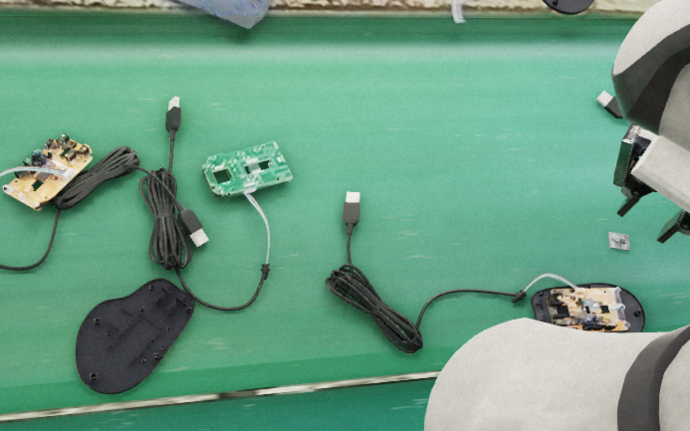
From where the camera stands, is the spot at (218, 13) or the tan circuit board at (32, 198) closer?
The tan circuit board at (32, 198).
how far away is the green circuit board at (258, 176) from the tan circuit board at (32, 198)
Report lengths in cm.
20.0 cm.
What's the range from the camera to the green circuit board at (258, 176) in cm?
91.5 cm.
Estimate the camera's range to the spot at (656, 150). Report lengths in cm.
76.0 cm.
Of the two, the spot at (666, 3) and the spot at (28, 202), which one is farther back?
The spot at (28, 202).
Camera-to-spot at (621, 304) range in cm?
94.9 cm.
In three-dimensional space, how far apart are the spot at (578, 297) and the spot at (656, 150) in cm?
21.8 cm.
